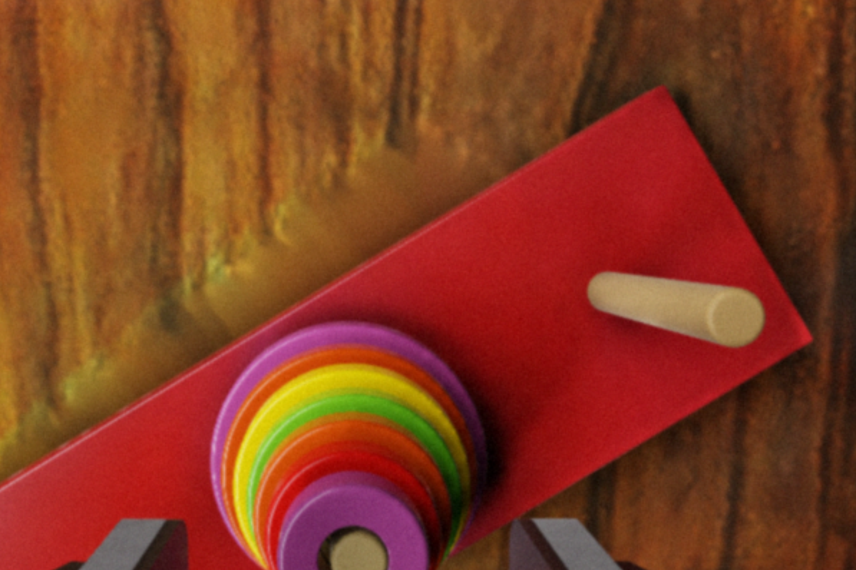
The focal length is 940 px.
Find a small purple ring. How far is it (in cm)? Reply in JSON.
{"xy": [298, 550], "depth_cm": 12.5}
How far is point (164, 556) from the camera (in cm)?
9.5
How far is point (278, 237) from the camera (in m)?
0.195
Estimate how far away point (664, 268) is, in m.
0.184
